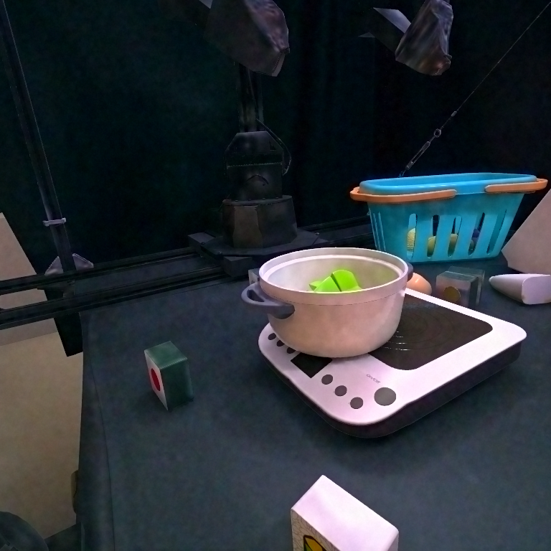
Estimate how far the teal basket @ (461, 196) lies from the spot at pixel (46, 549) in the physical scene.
55.5 centimetres
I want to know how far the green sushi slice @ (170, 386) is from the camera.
25.3 centimetres
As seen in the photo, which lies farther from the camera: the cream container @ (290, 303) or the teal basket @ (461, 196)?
the teal basket
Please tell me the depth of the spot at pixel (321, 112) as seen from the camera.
77.2 centimetres
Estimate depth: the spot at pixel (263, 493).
18.9 centimetres
